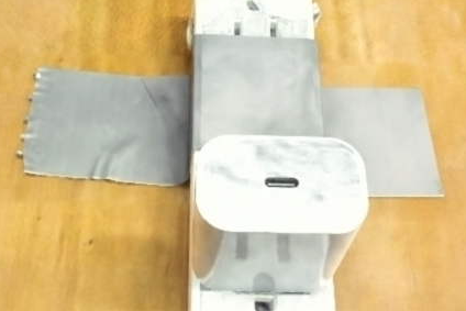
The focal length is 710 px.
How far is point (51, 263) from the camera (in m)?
0.24
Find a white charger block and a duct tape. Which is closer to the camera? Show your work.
White charger block: at (253, 218), depth: about 16.9 cm
Duct tape: at (175, 113), depth: about 26.0 cm
Depths: 16.9 < 26.0
Answer: white charger block
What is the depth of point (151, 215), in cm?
24.7
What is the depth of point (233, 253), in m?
0.18
